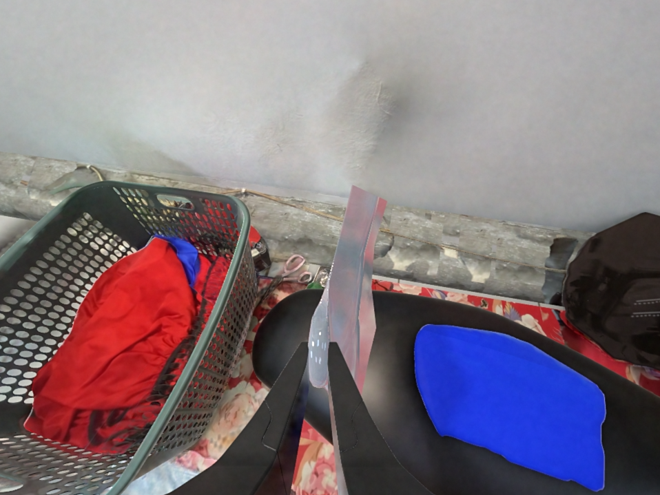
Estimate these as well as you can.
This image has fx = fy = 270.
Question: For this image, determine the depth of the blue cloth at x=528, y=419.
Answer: 373mm

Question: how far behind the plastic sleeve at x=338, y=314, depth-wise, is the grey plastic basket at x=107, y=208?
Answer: 536mm

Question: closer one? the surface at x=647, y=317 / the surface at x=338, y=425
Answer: the surface at x=338, y=425

